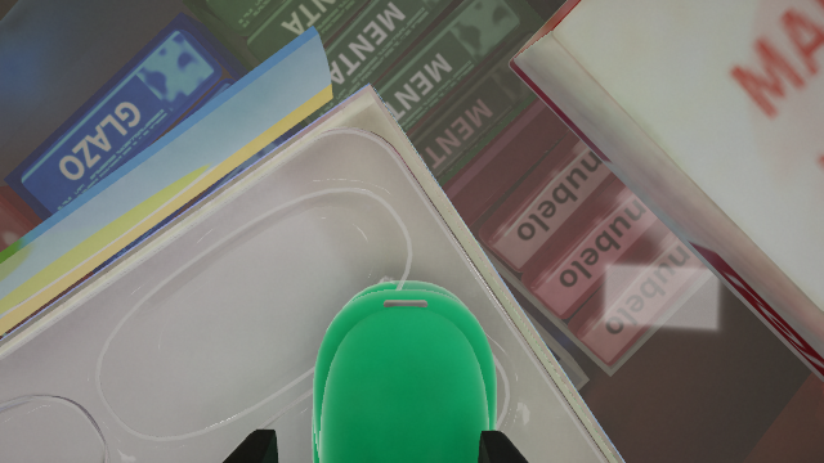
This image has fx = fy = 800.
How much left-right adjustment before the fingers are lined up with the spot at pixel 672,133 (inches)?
right 1.4
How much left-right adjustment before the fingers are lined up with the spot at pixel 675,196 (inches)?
right 1.7
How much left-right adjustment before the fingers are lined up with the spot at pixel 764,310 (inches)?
right 2.5
